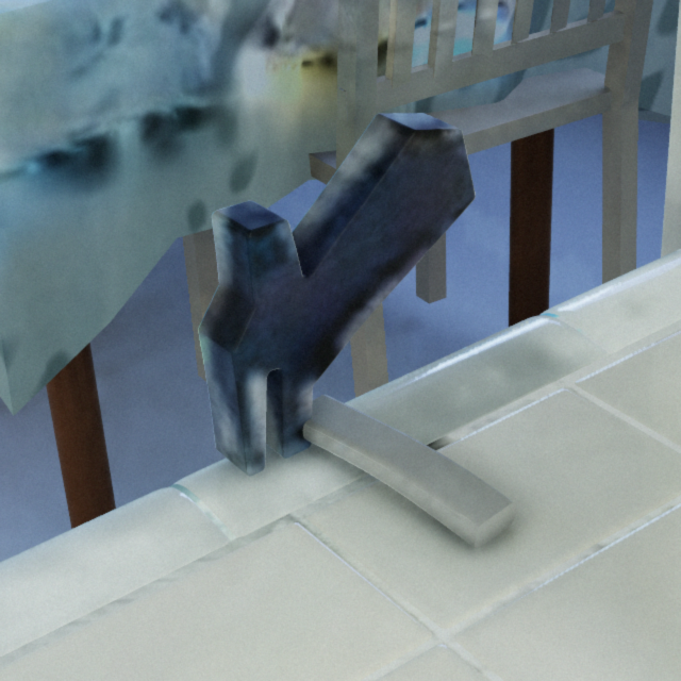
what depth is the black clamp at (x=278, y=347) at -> 0.446 meters
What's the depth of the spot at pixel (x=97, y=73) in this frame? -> 1.448 meters
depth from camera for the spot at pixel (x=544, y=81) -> 1.817 meters
